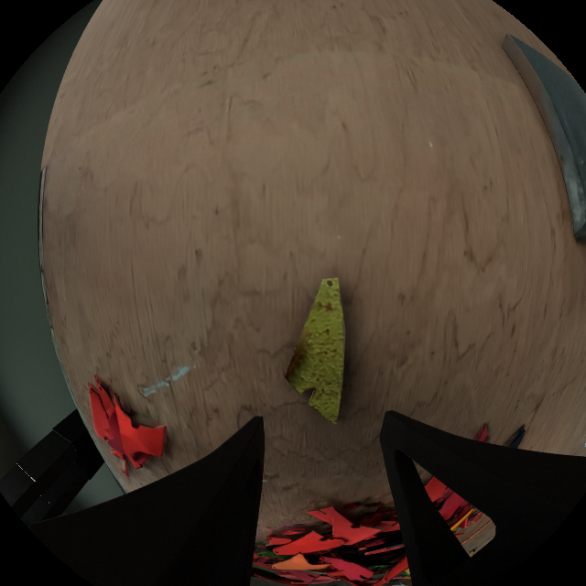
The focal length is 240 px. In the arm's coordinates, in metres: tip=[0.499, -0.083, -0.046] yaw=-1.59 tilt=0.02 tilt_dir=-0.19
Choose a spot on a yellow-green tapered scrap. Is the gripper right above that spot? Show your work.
Yellow-green tapered scrap: pixel (324, 353)
Where the gripper would land: (315, 378)
Offset right in the image ≈ 0.004 m
Offset up in the image ≈ 0.013 m
Image right, in the arm's axes = (cos(yaw), sin(yaw)) = (cos(-1.59), sin(-1.59)) = (-0.019, -1.000)
Image up, in the arm's axes = (-sin(yaw), cos(yaw)) = (1.000, -0.019)
Move = offset right × image right + offset up × image up = 0.004 × (-0.019, -1.000) + 0.013 × (1.000, -0.019) = (0.013, -0.004) m
Target = tip + move = (0.499, -0.083) + (0.013, -0.004) = (0.512, -0.087) m
Distance to move = √(0.013² + (-0.004)²) = 0.014 m
Lined up (within 0.02 m)? 0.014 < 0.02, so yes
